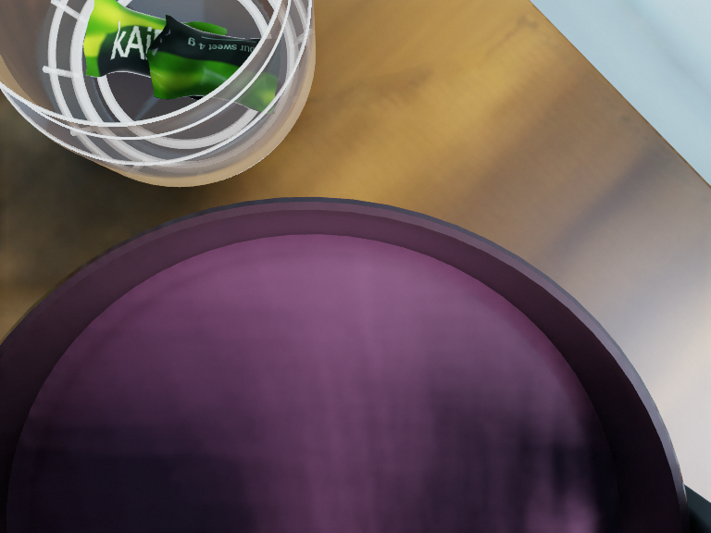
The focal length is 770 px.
> camera to the point at <597, 315> distance pls
It's roughly 10.5 in from the lens.
> is the camera less than 9 in away from the point at <413, 380>
Answer yes or no.
yes
> Could you tell me how far apart the point at <295, 424> and the point at <574, 322> really are?
The distance is about 1.5 in.
> Find the distance between the point at <417, 399> and the camera.
Roughly 4.0 in.
> what is distance of the point at <295, 424> to the camera
The point at <295, 424> sits about 4.0 in away.
> i need the depth for the point at <574, 322>
Roughly 3.5 in from the viewpoint.
